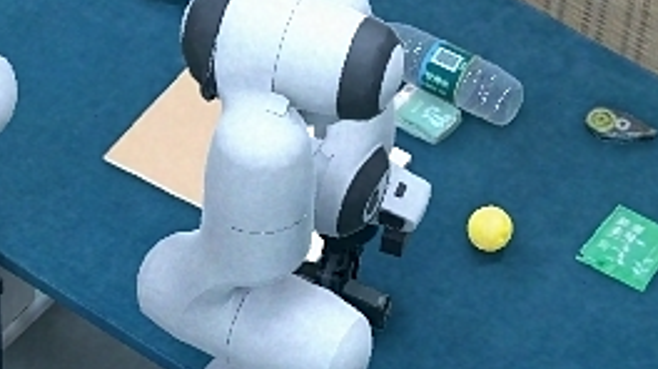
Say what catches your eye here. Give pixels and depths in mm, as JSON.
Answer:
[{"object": "clear water bottle", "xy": [429, 66], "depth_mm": 4468}, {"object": "green packet", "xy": [624, 245], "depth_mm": 4359}]

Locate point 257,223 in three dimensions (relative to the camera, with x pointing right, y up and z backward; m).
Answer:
(-0.069, -0.037, -3.627)

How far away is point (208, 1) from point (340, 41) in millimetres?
136

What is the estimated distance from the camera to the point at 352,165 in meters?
3.963

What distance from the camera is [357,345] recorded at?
3.761 meters

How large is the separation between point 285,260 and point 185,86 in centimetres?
85.1

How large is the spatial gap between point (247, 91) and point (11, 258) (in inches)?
31.00

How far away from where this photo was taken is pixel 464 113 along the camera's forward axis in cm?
449.6

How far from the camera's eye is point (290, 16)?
3588 mm

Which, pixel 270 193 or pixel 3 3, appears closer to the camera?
pixel 270 193

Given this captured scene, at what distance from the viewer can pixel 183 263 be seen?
12.355ft

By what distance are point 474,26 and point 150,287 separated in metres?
0.916

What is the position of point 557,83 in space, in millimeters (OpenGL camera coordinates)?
(275, 122, -4536)

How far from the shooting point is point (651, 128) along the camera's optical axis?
14.692 feet

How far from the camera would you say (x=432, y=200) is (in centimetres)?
440.2

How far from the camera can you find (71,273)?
4.304m
